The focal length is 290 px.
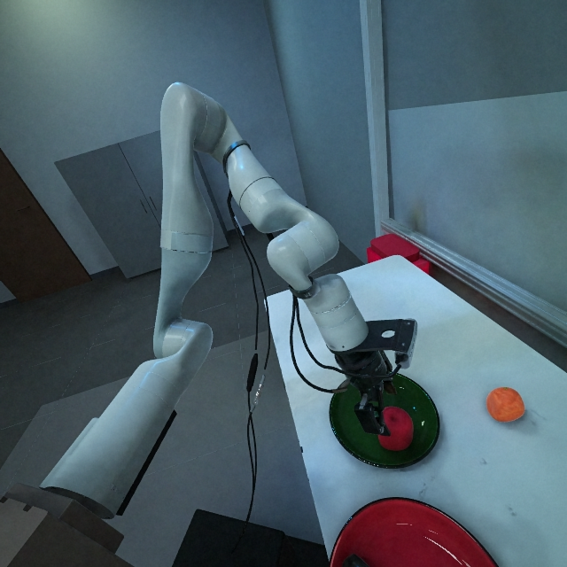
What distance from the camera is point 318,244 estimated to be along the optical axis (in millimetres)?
391

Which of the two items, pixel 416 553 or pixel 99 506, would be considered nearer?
pixel 99 506

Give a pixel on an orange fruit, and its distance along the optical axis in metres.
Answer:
(498,404), 0.553 metres

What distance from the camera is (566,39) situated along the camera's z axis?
59.7cm

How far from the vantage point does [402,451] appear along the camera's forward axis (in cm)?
56.6

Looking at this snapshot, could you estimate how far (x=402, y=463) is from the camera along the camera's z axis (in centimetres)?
52.3

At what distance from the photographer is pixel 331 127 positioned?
201.5 centimetres

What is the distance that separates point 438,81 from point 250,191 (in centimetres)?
95.4

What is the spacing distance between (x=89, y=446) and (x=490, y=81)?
3.937ft

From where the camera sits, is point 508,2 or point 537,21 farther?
point 508,2

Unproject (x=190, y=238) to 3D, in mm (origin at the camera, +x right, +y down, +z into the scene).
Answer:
(-164, -79, 506)

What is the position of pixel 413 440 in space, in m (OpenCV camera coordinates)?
(0.262, 0.318, 0.578)

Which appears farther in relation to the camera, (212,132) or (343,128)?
(343,128)

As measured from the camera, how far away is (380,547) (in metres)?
0.458

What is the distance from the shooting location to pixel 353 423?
25.12 inches

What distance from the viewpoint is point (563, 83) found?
625 mm

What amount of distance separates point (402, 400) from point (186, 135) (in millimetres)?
693

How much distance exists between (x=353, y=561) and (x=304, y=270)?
0.433 meters
